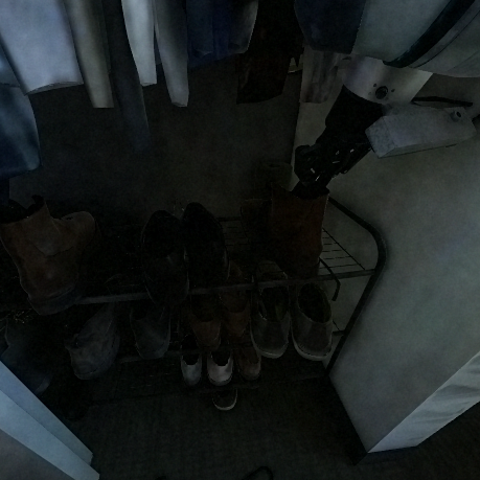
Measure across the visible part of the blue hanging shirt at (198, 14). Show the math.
True size ≈ 2.4 cm
Edge pixels: (186, 14), (212, 14)
Size in pixels = 212 − 186 = 26 px
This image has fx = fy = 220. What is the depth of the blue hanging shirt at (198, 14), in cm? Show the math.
Depth = focal length × true size / size in pixels = 220 × 2.4 / 26 = 20.3 cm
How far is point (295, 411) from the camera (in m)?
0.704
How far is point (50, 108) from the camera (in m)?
0.675
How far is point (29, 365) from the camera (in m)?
0.508
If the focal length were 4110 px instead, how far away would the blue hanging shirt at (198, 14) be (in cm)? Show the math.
Depth = focal length × true size / size in pixels = 4110 × 2.4 / 26 = 379.4 cm
